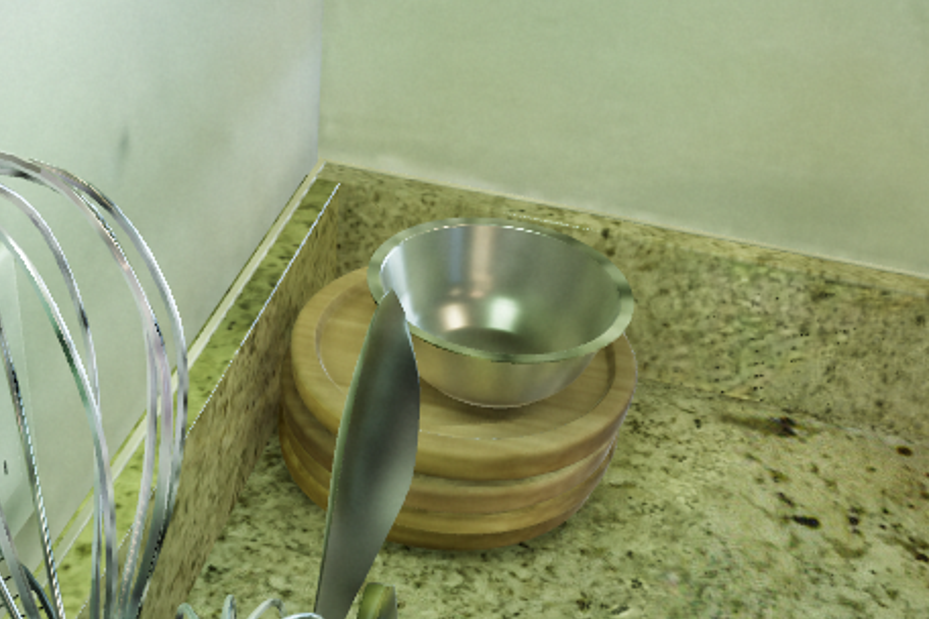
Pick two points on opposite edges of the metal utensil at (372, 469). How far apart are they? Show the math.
Physical span ≈ 8.7 cm
Edge pixels: (355, 596), (397, 297)
Apparent span = √((397 − 355)² + (596 − 297)²) = 302 px
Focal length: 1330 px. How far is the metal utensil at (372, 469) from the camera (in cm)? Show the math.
Depth = focal length × physical span ÷ apparent span = 1330 × 8.7 ÷ 302 = 38.3 cm
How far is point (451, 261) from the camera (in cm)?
73.8
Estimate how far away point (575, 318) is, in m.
0.73
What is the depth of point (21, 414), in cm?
35.4
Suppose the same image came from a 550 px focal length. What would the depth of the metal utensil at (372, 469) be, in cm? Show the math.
Depth = focal length × physical span ÷ apparent span = 550 × 8.7 ÷ 302 = 15.8 cm
